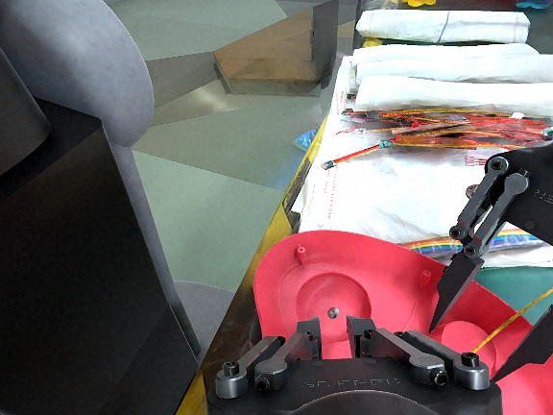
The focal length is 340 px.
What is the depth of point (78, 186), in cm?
21.4
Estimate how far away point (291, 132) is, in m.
1.70
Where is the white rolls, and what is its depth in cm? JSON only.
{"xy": [510, 89], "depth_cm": 40.2}
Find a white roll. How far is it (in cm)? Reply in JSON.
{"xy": [434, 31], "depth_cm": 61.4}
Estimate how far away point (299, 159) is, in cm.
153.5
